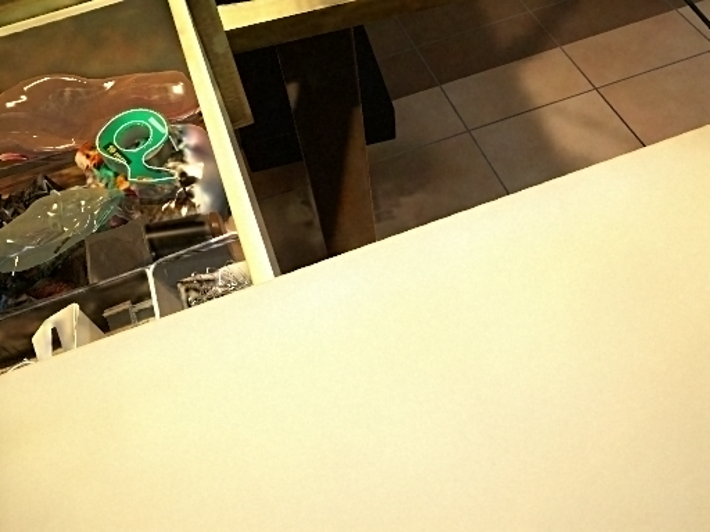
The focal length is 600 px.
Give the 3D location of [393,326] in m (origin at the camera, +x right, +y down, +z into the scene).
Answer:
(0.015, 0.024, 0.235)

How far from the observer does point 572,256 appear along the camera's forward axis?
0.244 metres

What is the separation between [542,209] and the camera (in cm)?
25.7

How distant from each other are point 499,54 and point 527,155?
1.235 feet

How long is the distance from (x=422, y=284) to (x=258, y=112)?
3.825 feet

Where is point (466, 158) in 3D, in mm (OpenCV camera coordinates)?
(275, -265, 1484)

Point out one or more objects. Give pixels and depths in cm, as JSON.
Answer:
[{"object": "green tape dispenser", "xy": [153, 126], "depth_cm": 49.4}]

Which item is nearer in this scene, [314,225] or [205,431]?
[205,431]

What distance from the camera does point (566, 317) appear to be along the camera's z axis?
230mm

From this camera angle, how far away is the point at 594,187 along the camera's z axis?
0.855 ft

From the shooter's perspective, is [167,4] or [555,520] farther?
[167,4]

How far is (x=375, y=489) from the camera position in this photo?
0.204m

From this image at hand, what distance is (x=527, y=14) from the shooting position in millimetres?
1749

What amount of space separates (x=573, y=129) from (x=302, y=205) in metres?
0.698

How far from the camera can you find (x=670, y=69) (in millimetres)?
1573

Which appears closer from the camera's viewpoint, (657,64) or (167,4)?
(167,4)

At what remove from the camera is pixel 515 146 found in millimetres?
1490

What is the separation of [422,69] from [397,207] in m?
0.479
